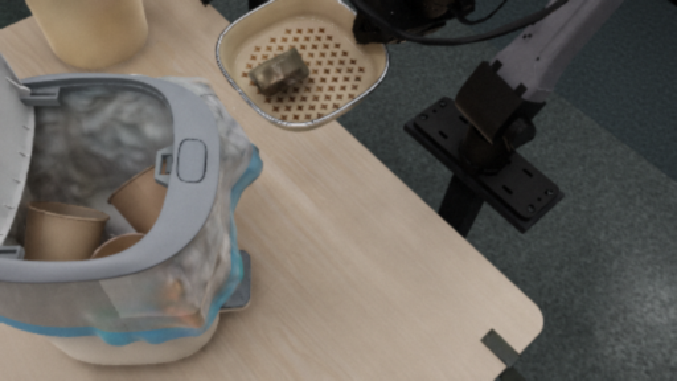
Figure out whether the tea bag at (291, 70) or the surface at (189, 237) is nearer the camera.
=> The surface at (189, 237) sits closer.
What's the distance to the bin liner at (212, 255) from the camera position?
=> 485 mm, roughly.
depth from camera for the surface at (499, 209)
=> Estimated at 759 mm.
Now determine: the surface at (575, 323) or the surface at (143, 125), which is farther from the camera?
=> The surface at (575, 323) is more distant.
